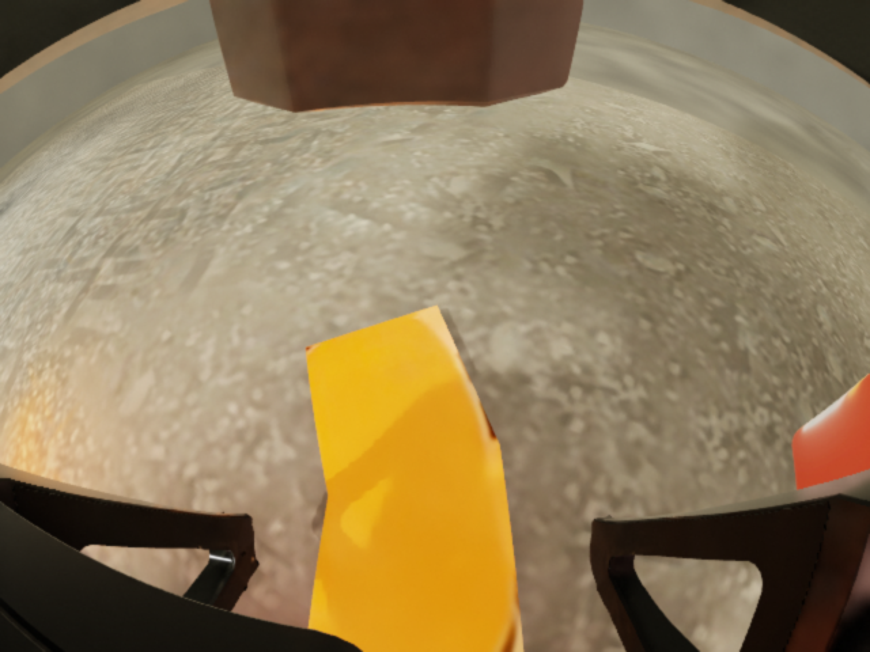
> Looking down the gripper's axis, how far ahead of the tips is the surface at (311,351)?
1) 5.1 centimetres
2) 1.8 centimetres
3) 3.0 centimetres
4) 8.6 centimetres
1
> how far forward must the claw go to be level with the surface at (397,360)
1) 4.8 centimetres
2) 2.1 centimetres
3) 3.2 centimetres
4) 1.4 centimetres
1
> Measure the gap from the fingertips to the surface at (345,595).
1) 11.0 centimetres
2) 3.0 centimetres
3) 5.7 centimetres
2
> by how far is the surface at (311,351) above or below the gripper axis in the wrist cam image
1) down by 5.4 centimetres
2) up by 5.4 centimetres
2
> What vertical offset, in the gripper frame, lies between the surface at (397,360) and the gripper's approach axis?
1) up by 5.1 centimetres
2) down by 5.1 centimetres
1
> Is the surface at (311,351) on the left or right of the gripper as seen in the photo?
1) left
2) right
1
